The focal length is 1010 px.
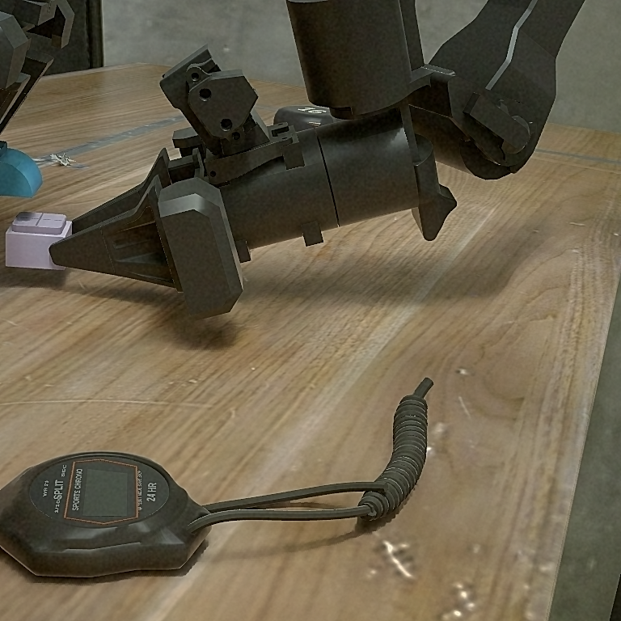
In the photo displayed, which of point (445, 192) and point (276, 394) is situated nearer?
point (276, 394)

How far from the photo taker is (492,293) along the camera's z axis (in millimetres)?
630

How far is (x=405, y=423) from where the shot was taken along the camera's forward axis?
1.376 feet

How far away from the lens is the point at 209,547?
0.342 m

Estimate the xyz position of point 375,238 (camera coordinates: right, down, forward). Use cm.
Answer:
(4.7, -5.2, 72.2)

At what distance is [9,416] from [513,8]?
0.352 meters

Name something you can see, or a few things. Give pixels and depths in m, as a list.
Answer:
- purple toy building block (27, 241): 0.547 m

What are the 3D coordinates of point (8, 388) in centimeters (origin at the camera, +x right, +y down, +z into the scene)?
(-13.2, 3.4, 43.9)

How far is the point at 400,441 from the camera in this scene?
1.344 ft

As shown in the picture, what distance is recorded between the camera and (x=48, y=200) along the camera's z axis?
73.1 cm

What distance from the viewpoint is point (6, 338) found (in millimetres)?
490

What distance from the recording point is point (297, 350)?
51.2cm

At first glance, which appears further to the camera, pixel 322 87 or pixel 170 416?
pixel 322 87

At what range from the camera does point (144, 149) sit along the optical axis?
927mm

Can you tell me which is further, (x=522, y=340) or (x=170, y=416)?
(x=522, y=340)

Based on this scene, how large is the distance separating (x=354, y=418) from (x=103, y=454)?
0.418 ft

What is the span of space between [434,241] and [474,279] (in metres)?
0.084

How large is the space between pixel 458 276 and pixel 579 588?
3.283ft
